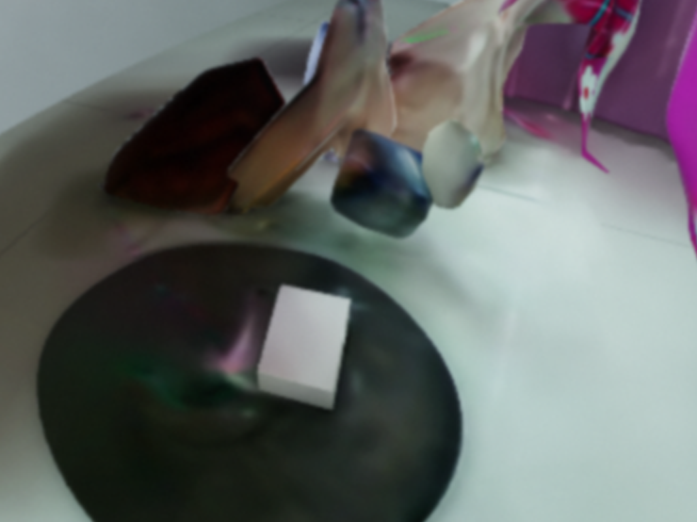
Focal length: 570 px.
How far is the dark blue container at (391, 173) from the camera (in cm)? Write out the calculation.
Physical size: about 9.7 cm
Edges: (339, 168), (432, 203)
Apparent size = sqrt((432 - 339)^2 + (203 - 168)^2) = 99 px
Depth = focal length * physical size / apparent size = 570 * 9.7 / 99 = 55.8 cm
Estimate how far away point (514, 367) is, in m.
0.500
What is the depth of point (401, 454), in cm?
39.7
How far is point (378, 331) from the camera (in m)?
0.499
